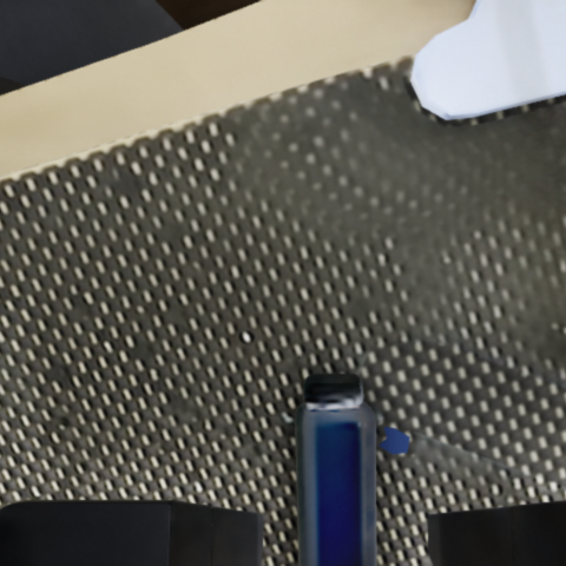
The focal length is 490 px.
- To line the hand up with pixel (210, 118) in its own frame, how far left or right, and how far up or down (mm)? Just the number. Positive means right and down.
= (-43, -127)
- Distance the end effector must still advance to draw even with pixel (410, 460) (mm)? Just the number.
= 45
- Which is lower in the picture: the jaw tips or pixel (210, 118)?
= the jaw tips
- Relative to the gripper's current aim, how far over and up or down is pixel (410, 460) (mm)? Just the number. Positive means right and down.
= (28, -9)
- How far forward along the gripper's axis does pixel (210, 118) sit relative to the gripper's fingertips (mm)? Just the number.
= 9
